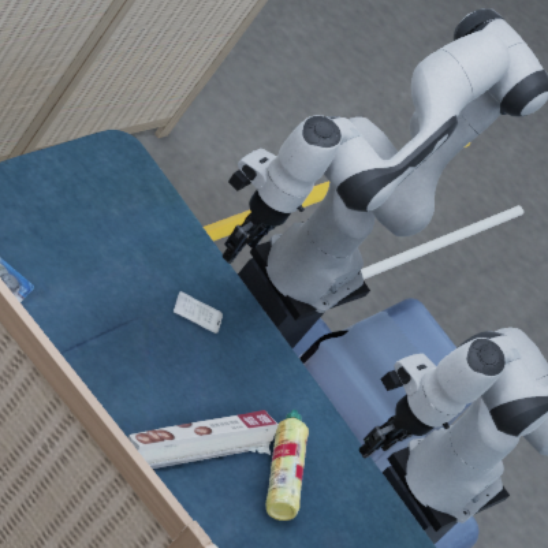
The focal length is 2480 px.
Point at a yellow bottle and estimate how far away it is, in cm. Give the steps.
Position in the image: (291, 461)
Opposite edges: (280, 520), (293, 418)
Apparent span = sqrt((293 - 280)^2 + (520 - 418)^2) = 103 px
Real span: about 20.1 cm
Depth = focal length * real span / apparent span = 2480 * 20.1 / 103 = 484.0 cm
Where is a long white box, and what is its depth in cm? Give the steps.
Position in the image: (216, 444)
Opposite edges: (201, 421), (208, 458)
Apparent span = sqrt((208 - 201)^2 + (458 - 421)^2) = 38 px
Real span: about 7.0 cm
Depth = focal length * real span / apparent span = 2480 * 7.0 / 38 = 456.8 cm
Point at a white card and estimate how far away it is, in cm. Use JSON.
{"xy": [194, 310], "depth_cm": 473.0}
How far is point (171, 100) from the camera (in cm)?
593.0
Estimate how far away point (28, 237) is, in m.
4.639
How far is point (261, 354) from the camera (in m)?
4.756
